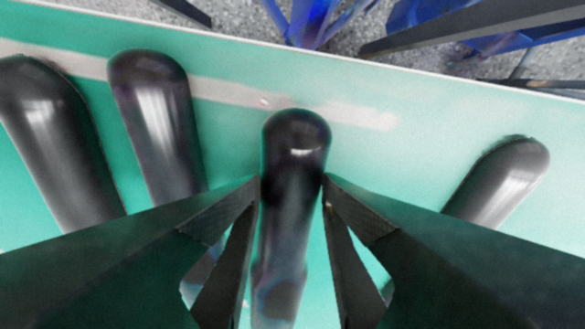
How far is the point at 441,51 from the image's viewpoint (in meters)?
0.839

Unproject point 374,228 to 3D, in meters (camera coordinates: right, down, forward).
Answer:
(0.017, 0.013, 0.035)

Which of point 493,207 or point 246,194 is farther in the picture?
point 493,207

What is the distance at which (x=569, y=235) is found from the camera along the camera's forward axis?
0.141 m

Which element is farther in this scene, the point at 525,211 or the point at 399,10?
the point at 399,10

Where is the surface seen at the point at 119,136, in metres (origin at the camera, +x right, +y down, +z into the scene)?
(-0.098, -0.016, 0.098)

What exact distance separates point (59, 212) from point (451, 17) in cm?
61.9

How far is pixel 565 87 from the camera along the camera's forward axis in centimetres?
60.6

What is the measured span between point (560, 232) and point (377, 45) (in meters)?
0.723

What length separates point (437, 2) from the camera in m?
0.567

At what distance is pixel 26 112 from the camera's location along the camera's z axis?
75 mm

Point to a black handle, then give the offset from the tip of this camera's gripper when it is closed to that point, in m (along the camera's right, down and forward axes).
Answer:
(301, 154), offset (0.004, -0.014, -0.022)

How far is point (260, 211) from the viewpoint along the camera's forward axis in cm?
9.5

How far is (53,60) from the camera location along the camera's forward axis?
8.1 cm

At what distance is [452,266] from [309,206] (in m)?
0.067

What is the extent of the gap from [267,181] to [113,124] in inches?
3.64

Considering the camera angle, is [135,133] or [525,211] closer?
[135,133]

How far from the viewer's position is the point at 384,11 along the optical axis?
76.7 centimetres
